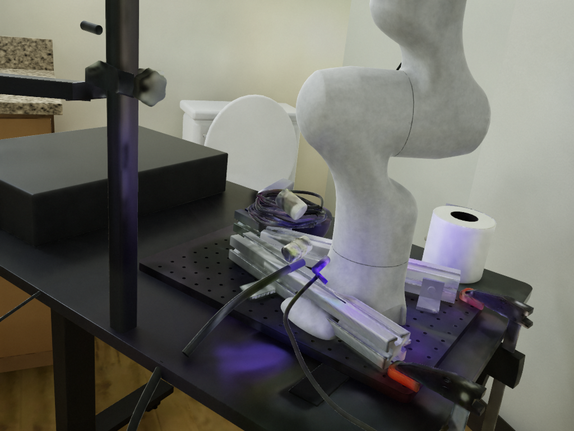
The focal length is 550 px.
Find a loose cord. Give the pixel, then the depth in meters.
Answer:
(211, 326), 0.672 meters

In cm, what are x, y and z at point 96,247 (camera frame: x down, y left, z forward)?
(5.3, 31.3, 90.7)

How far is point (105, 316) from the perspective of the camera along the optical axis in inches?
28.44

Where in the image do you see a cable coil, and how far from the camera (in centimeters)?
[264, 200], 92.3 centimeters

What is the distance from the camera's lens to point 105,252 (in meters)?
0.893

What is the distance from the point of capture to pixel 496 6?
1512 mm

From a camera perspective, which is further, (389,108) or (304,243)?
(304,243)

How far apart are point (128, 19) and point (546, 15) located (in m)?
1.179

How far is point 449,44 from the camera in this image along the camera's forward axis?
2.074 feet

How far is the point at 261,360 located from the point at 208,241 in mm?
322

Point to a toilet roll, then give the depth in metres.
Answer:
[465, 247], 0.908 metres

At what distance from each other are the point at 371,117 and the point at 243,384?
0.343 metres

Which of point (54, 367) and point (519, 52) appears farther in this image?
point (519, 52)

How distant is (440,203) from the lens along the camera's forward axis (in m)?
1.770

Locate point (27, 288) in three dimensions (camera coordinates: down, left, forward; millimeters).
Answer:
(104, 369, 784)

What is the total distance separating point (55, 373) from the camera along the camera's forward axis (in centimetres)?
128.0

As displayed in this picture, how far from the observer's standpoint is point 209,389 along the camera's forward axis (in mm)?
612

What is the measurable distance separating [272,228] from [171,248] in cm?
16.9

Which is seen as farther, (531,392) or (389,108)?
(531,392)

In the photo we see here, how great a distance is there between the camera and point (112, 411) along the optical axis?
4.871 ft
